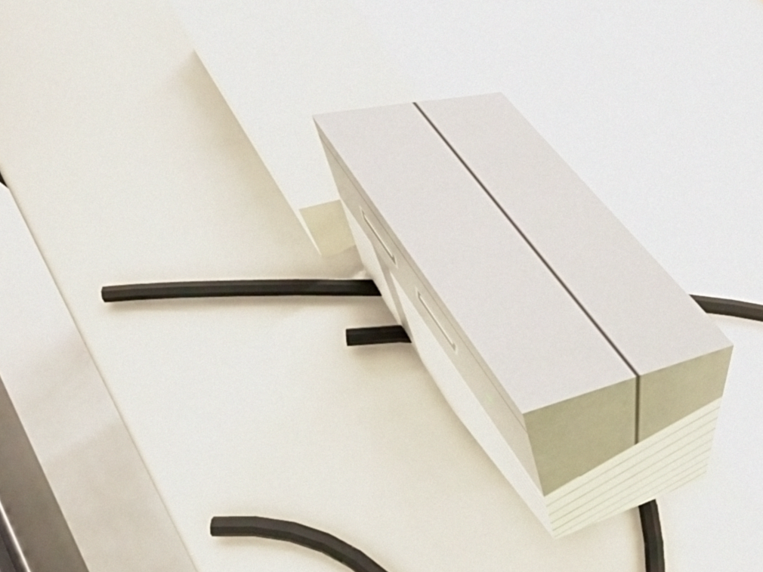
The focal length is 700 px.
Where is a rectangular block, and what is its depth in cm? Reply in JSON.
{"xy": [634, 370], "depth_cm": 10.5}
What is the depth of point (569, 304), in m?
0.111
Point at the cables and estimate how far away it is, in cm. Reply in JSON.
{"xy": [127, 289], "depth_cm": 19.4}
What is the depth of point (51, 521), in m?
0.188
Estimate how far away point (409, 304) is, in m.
0.148
